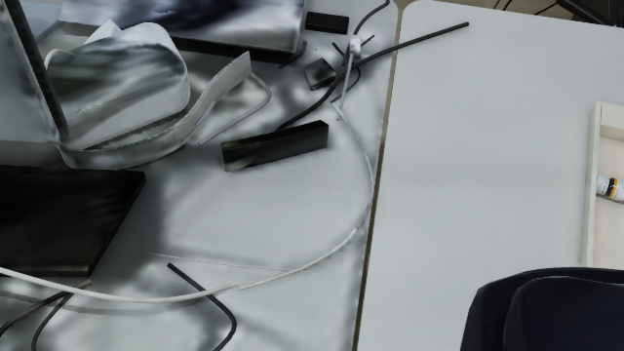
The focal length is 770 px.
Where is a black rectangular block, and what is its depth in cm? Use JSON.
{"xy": [318, 22], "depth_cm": 102.3}
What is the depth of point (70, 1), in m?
0.984
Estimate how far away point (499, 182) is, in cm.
91.6
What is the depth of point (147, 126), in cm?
93.9
